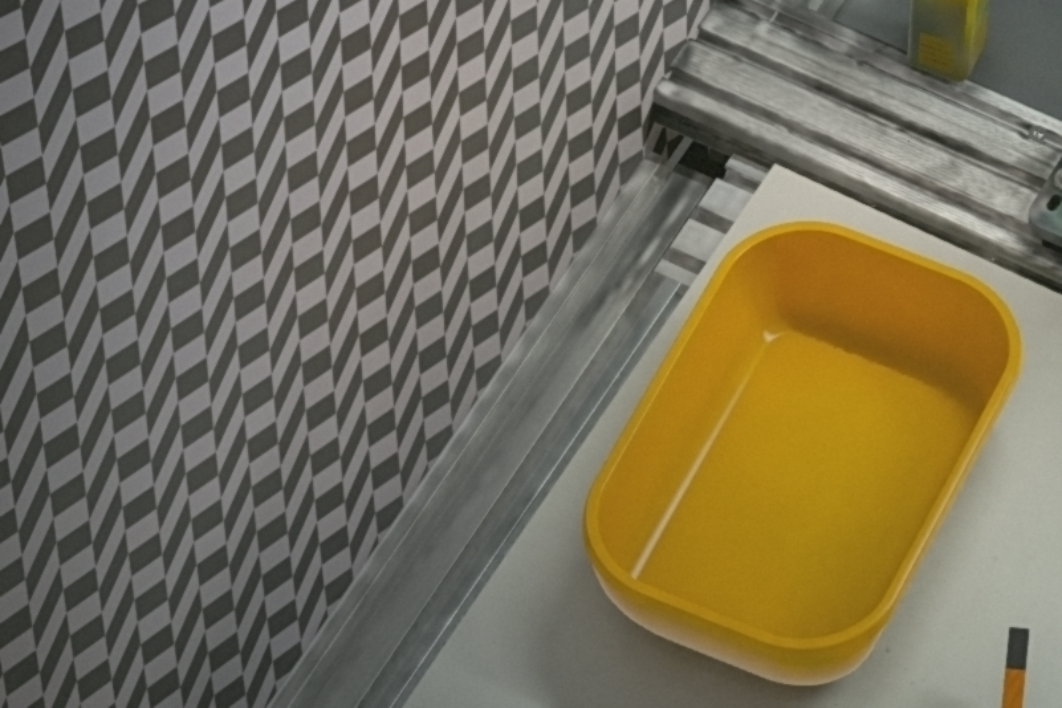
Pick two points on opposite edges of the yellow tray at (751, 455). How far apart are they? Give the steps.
Actual span ≈ 16.7 cm
Opposite edges: (657, 370), (941, 523)
Span in pixels = √((941 − 657)² + (523 − 370)²) = 323 px
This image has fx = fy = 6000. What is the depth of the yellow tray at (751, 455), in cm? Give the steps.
Distance from the camera = focal length × actual span ÷ span in pixels = 6000 × 16.7 ÷ 323 = 310.2 cm
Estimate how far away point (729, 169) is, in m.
3.200
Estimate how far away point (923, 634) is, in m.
3.014
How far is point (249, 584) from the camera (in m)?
2.943
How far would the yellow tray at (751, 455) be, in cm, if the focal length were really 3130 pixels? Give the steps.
Distance from the camera = focal length × actual span ÷ span in pixels = 3130 × 16.7 ÷ 323 = 161.8 cm
